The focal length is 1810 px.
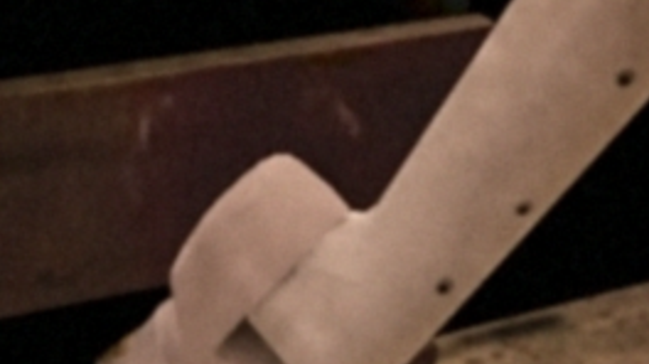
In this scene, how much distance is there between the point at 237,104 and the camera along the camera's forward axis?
3.398 feet

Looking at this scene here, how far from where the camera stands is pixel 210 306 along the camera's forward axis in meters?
0.90

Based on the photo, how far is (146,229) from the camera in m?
1.04

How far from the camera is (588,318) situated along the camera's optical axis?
2346mm

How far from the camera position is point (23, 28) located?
1.35m

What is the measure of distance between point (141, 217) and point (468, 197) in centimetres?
25.2

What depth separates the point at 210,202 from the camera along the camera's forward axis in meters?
1.06

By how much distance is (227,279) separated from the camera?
0.88 m

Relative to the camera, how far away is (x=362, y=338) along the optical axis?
862mm

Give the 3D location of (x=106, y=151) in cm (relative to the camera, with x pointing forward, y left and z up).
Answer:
(100.1, 12.1, 1.7)

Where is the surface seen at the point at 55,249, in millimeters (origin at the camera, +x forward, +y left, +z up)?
(1011, 151, -38)

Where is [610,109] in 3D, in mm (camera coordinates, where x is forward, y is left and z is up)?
(830, -129, 33)

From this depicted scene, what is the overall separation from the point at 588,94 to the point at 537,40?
0.110 feet

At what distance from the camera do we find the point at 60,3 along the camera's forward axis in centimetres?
140.2
